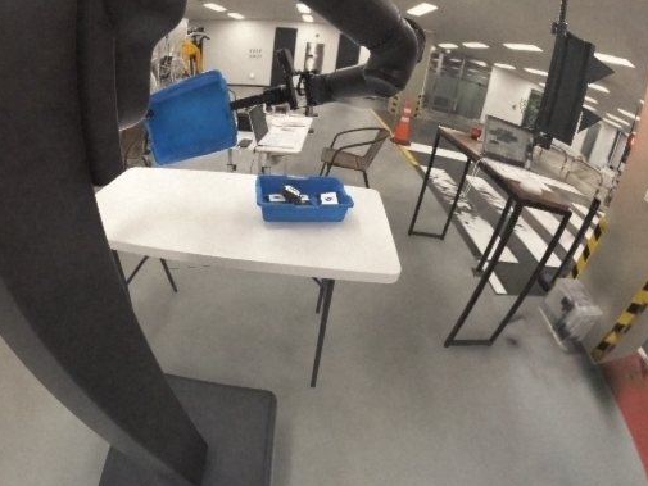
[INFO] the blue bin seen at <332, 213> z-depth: 0.99 m
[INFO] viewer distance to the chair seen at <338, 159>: 2.60 m
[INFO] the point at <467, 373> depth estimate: 1.41 m
